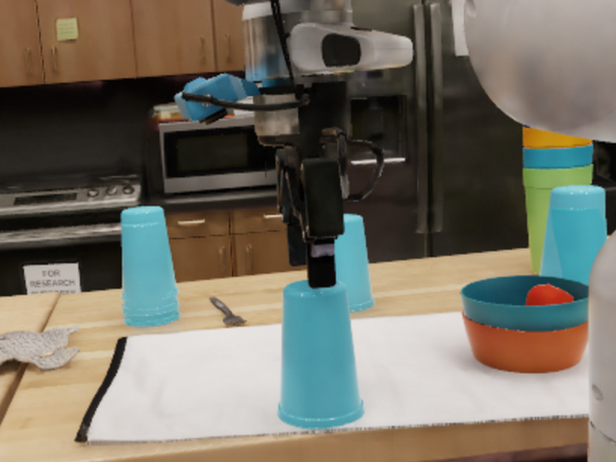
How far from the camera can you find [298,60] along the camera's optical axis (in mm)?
603

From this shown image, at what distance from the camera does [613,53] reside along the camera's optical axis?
0.286 meters

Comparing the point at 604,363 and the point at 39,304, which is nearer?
the point at 604,363

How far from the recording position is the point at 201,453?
637 millimetres

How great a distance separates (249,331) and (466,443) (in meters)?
0.324

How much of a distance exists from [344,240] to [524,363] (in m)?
0.307

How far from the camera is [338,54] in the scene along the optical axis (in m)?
0.593

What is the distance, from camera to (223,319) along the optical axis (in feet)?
3.250

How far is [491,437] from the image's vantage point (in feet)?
2.245

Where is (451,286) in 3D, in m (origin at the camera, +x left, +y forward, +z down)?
(-0.192, 1.101, 0.076)

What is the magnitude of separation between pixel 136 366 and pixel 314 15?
42.0cm

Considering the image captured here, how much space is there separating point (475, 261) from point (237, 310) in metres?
0.407

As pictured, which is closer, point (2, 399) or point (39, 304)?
point (2, 399)

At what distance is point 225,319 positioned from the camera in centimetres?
99.1

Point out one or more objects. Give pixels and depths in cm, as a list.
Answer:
- blue cup (329,399): 65.6 cm
- gray crocheted animal (11,346): 90.9 cm
- white towel (137,390): 75.3 cm

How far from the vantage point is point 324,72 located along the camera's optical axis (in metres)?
0.613

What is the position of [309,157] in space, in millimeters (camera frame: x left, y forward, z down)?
(0, 626, -58)

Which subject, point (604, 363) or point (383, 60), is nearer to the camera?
point (604, 363)
